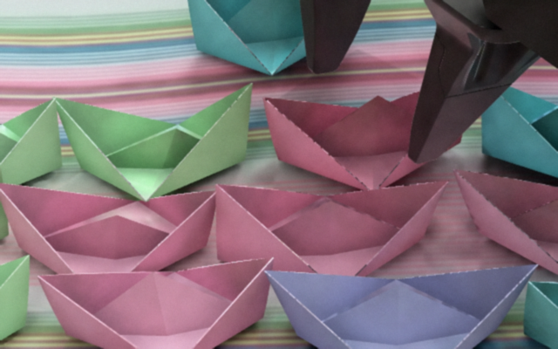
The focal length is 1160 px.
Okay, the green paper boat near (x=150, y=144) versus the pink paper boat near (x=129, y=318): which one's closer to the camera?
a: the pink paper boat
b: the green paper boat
a

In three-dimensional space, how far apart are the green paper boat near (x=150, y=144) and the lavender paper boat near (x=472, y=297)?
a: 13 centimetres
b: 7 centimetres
a

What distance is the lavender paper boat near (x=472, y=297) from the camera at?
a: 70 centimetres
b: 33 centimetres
b

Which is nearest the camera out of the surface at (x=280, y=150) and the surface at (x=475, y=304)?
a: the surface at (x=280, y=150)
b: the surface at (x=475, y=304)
b

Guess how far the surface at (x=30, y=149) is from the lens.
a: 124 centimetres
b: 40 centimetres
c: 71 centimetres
b

